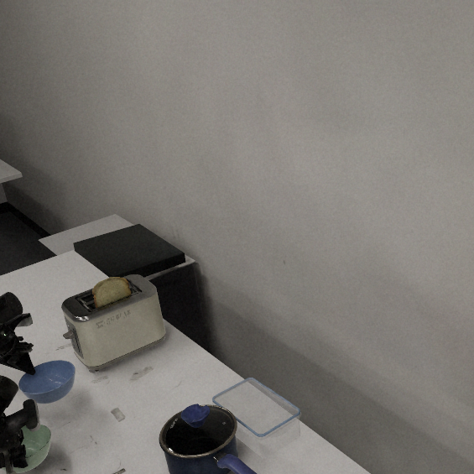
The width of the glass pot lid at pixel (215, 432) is 0.6 ft.
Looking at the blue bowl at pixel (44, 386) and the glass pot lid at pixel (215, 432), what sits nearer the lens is the glass pot lid.
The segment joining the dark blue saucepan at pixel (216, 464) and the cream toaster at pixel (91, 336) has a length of 2.0 ft.
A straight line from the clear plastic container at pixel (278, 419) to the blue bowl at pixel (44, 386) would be 2.0 ft long.
